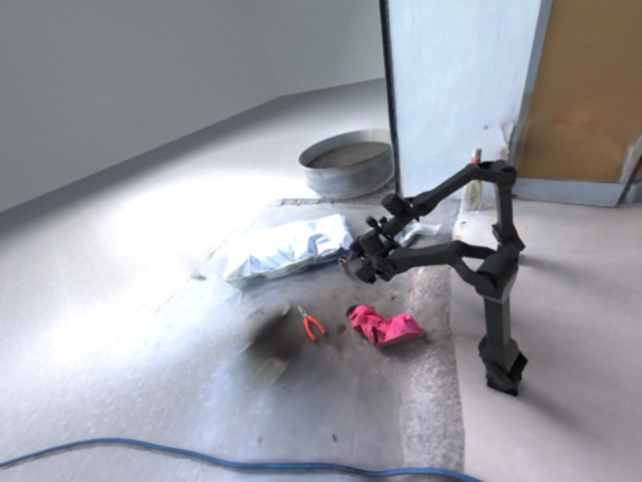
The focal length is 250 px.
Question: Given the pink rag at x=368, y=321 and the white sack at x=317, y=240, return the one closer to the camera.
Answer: pink rag

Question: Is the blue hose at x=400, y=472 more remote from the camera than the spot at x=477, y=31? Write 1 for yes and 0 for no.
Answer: 0

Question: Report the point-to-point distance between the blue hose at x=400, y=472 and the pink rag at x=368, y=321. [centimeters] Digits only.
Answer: 40.0

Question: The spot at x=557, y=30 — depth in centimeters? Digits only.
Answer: 86.6

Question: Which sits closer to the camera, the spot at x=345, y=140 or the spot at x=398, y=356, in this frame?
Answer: spot at x=398, y=356

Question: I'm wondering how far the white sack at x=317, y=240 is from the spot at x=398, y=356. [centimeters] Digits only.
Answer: 64.6

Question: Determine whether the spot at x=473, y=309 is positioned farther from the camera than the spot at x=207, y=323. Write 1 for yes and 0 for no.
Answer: 0

